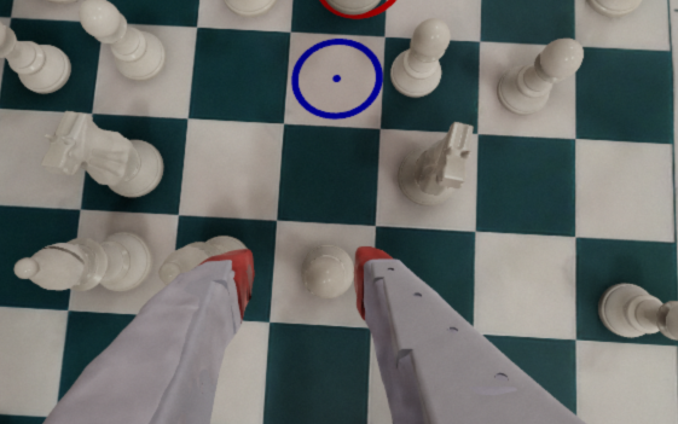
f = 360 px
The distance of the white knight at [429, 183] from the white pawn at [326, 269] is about 45 mm.
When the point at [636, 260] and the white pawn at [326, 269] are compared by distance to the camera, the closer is the white pawn at [326, 269].
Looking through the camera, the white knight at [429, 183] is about 121 mm away.
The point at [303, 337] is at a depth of 135 mm.
